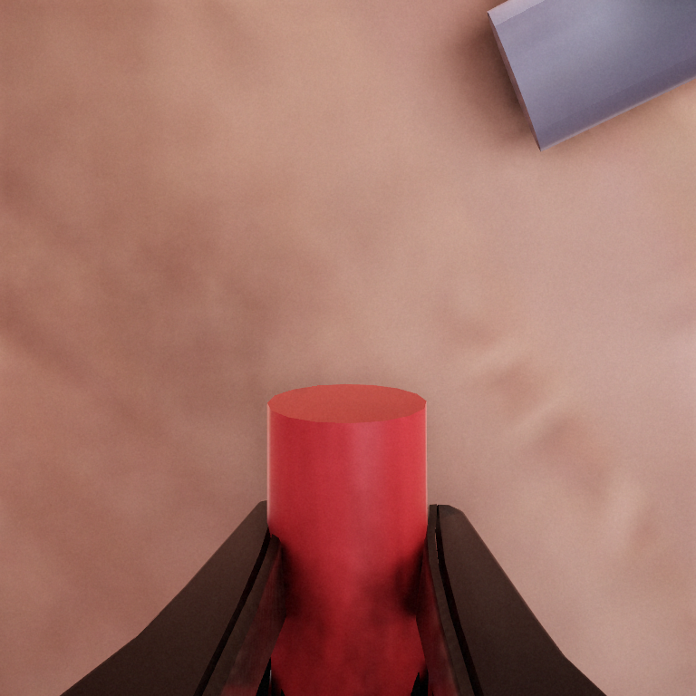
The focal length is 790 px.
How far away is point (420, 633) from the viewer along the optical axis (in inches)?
3.25

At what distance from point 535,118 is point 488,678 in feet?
0.223

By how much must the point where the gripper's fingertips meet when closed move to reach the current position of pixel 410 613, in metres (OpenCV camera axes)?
(0.006, 0.004, -0.013)

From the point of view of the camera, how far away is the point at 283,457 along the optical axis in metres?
0.084

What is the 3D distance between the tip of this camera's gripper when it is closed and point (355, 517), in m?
0.020

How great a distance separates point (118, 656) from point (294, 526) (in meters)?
0.026

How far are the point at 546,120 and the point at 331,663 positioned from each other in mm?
70

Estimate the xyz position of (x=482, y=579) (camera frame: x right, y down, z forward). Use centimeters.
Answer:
(1.3, 2.3, 7.8)

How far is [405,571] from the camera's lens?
8.5cm

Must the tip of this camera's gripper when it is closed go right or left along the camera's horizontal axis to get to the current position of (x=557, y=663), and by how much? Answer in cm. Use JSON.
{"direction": "right", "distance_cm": 1.6}

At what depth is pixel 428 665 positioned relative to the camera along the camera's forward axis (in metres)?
0.077

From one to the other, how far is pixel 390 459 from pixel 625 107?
0.186 feet

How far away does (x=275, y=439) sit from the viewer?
85mm

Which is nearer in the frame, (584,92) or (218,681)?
(218,681)

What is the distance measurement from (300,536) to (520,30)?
6.6 centimetres

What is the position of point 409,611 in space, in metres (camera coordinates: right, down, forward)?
(0.007, 0.029, 0.086)

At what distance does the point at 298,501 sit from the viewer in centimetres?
8.3

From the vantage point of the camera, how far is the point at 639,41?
0.094 meters

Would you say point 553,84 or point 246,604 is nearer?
point 246,604

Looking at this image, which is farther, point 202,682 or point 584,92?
point 584,92

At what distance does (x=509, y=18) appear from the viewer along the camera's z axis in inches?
3.85

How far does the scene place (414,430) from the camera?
0.084 meters

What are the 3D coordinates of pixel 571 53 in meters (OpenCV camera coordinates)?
(0.027, -0.036, 0.095)
